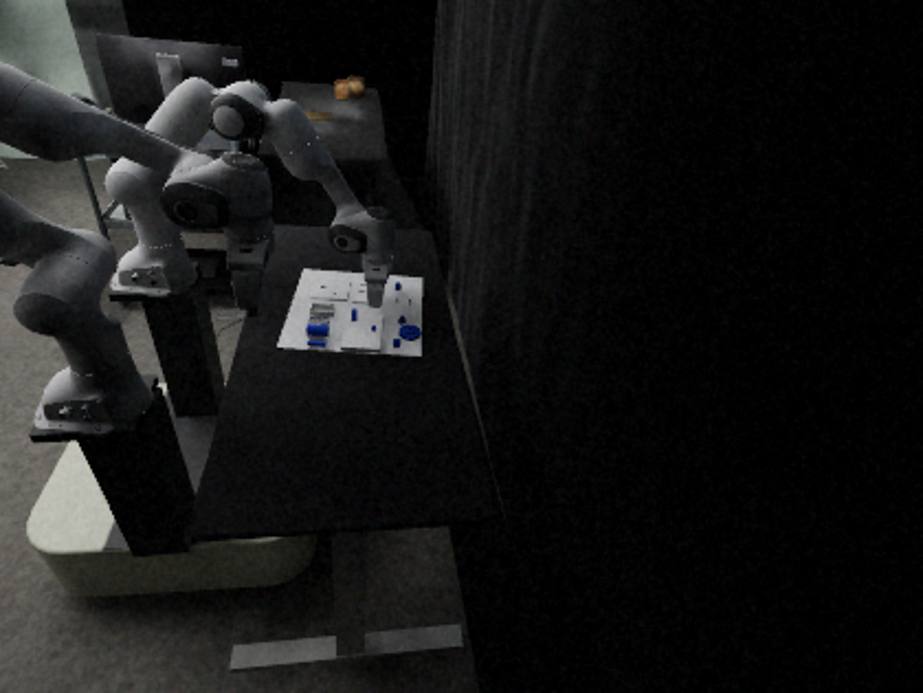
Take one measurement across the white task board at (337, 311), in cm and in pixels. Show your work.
Physical span ≈ 38.1 cm
Endpoints: (290, 308), (421, 318)
Span in pixels = sqrt((421 - 290)^2 + (318 - 308)^2) = 131 px
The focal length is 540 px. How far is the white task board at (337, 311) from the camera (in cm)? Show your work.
Depth = focal length * physical span / span in pixels = 540 * 38.1 / 131 = 157.1 cm
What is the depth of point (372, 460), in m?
1.174
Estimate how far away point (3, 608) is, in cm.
159.0
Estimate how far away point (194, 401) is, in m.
1.807
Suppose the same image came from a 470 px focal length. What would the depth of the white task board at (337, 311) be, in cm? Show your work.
Depth = focal length * physical span / span in pixels = 470 * 38.1 / 131 = 136.7 cm
